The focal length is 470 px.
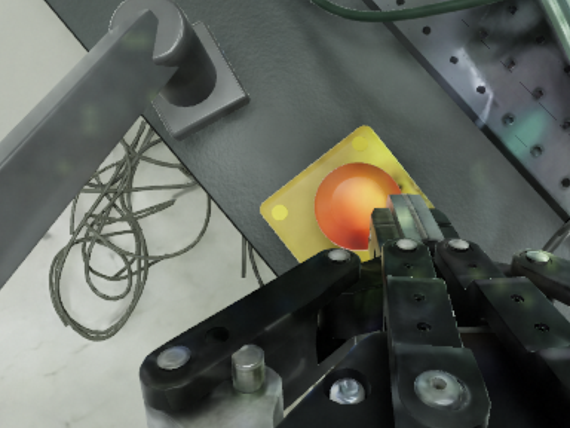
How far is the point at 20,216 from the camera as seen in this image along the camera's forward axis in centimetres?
18.7

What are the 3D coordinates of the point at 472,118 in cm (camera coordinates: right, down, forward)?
(11.9, -6.1, 28.9)

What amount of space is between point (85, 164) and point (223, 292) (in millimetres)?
868

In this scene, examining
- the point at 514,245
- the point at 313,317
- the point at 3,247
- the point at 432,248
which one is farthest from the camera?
the point at 514,245

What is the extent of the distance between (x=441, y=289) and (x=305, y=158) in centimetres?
21.2

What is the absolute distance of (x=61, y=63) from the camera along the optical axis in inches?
44.11

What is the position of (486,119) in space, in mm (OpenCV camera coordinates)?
(124, -58, 281)

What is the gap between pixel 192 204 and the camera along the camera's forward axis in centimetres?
107.1

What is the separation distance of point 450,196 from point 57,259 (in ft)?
3.192

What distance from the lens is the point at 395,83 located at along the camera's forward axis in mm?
299

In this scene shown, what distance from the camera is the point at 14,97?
3.683ft

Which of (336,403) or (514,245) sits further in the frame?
(514,245)

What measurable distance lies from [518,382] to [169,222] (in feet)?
3.388

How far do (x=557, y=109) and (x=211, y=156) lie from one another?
218 millimetres

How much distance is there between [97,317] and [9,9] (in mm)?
742

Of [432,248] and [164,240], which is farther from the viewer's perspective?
[164,240]

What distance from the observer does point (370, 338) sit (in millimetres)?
93

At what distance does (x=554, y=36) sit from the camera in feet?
0.921

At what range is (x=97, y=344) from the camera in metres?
1.065

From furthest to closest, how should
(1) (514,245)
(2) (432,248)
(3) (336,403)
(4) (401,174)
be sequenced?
(1) (514,245) → (4) (401,174) → (2) (432,248) → (3) (336,403)

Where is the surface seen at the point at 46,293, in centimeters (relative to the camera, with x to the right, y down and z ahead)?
(-51.0, 16.9, 108.2)

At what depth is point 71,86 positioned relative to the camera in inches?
7.90

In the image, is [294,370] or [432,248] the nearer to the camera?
[294,370]
